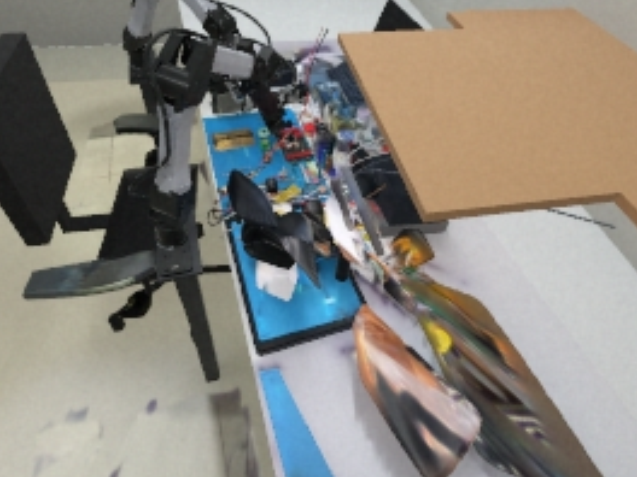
please estimate depth for pixel (208, 54)
A. 2205 mm
B. 1303 mm
C. 455 mm
D. 770 mm
D
So how far away from us is pixel (411, 213) in this picture?
A. 1030 mm
B. 121 mm
C. 248 mm
D. 505 mm
A
How far from pixel (208, 54) is pixel (281, 109)?
A. 211 mm
B. 354 mm
C. 125 mm
B
Please tell me whether pixel (293, 145) or pixel (271, 314) is farther from the camera.
A. pixel (271, 314)
B. pixel (293, 145)
B
Roughly how far is pixel (271, 314) from pixel (293, 145) in the actual scene?
A. 1083 mm
B. 546 mm
C. 138 mm
D. 275 mm
B
What's the camera's distance to pixel (276, 109)?
A. 1114 mm
B. 550 mm
A
Distance between pixel (411, 213) and pixel (276, 109) please
A. 269 mm
B. 440 mm
B
Camera distance of pixel (281, 109)?
A. 725 mm
B. 1694 mm
C. 1108 mm
C
